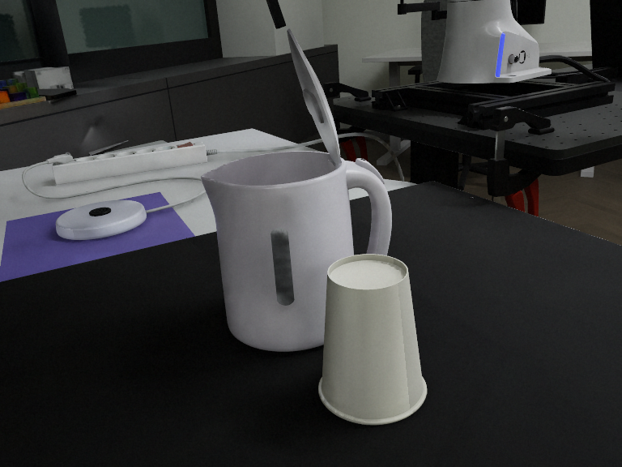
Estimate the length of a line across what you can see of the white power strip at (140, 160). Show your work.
True size ≈ 34.7 cm
Endpoints: (53, 173), (216, 149)
Apparent size = √((216 - 53)² + (173 - 149)²) = 165 px
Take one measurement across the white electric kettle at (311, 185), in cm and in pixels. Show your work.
True size ≈ 15.6 cm
Endpoints: (211, 205), (379, 173)
Apparent size = √((379 - 211)² + (205 - 173)²) = 171 px
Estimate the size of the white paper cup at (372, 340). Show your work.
True size ≈ 12.8 cm
Endpoints: (372, 253), (372, 424)
Apparent size = 424 - 253 = 171 px
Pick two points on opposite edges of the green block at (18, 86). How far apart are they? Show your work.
True size ≈ 13.0 cm
Endpoints: (5, 81), (38, 95)
Apparent size = √((38 - 5)² + (95 - 81)²) = 36 px
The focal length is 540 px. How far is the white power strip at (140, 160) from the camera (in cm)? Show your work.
Depth = focal length × true size / apparent size = 540 × 34.7 / 165 = 113.6 cm
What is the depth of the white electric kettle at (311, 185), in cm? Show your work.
Depth = focal length × true size / apparent size = 540 × 15.6 / 171 = 49.3 cm
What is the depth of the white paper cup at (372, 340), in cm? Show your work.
Depth = focal length × true size / apparent size = 540 × 12.8 / 171 = 40.4 cm
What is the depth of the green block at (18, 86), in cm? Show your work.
Depth = focal length × true size / apparent size = 540 × 13.0 / 36 = 195.0 cm
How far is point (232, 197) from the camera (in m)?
0.453
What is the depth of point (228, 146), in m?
1.382
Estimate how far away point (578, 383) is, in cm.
42.7
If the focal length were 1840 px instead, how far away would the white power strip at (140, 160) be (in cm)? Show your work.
Depth = focal length × true size / apparent size = 1840 × 34.7 / 165 = 387.0 cm
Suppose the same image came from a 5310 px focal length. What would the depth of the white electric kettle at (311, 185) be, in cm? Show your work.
Depth = focal length × true size / apparent size = 5310 × 15.6 / 171 = 484.4 cm
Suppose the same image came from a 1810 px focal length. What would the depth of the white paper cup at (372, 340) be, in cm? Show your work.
Depth = focal length × true size / apparent size = 1810 × 12.8 / 171 = 135.5 cm
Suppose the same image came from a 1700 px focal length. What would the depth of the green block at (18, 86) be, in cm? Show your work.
Depth = focal length × true size / apparent size = 1700 × 13.0 / 36 = 613.9 cm
